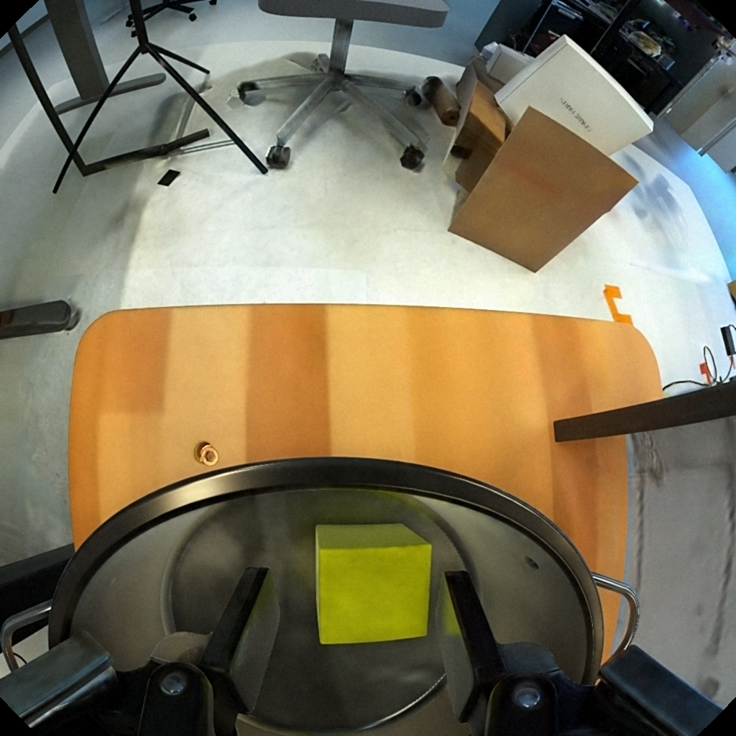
The gripper's vertical error to the point at (627, 555), expressed in its own frame, is 0.04 m down.
For the fingers to line up with the point at (627, 555), the hand should shift 0.14 m to the right.
The fingertips would come level with the point at (287, 446) after a forward move of 0.03 m.
For the jaws to point directly at the point at (323, 440), the camera frame direction is up.
